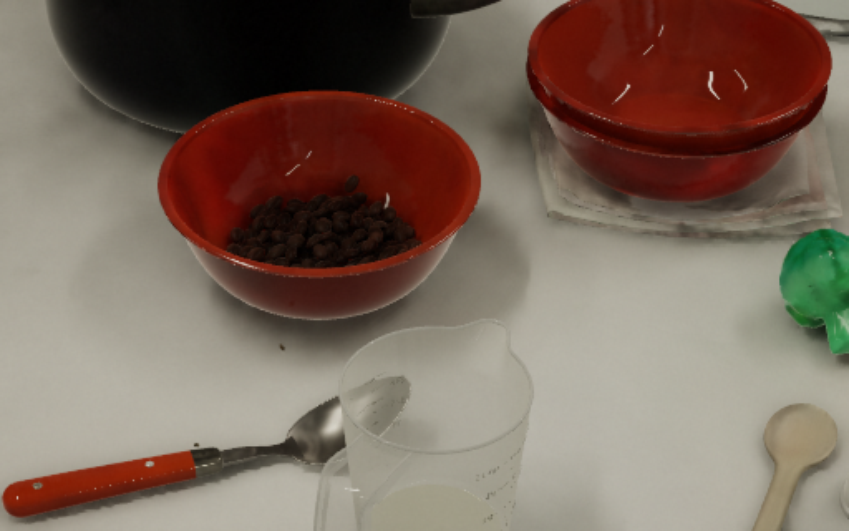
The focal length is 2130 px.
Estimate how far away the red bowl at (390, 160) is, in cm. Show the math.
Actual size: about 15.5 cm
Edges: (162, 205), (475, 205)
Size in the image = 475 - 162 = 313 px
Depth = focal length * actual size / size in the image = 2130 * 15.5 / 313 = 105.5 cm
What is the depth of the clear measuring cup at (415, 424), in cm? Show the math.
Actual size: about 7.6 cm
Edges: (343, 424), (526, 424)
Size in the image = 526 - 343 = 183 px
Depth = focal length * actual size / size in the image = 2130 * 7.6 / 183 = 88.5 cm
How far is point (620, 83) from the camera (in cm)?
121.2
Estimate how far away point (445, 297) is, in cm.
108.9
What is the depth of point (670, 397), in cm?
102.9
